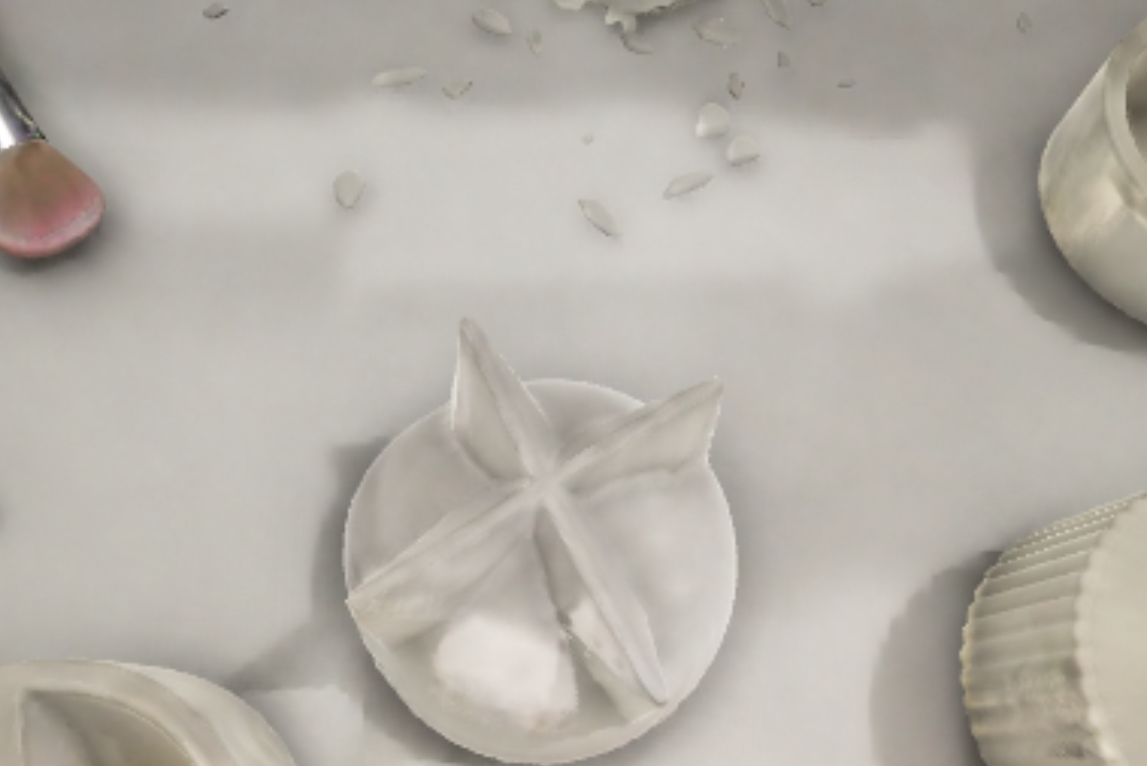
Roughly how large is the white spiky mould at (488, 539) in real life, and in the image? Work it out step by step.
Actual size ~ 8.0 cm
Edges: (351, 507), (735, 598)
Apparent size = sqrt((735 - 351)**2 + (598 - 507)**2) = 395 px
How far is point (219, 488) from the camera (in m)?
0.219
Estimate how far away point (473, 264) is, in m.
0.241
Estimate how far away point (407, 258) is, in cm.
24.1
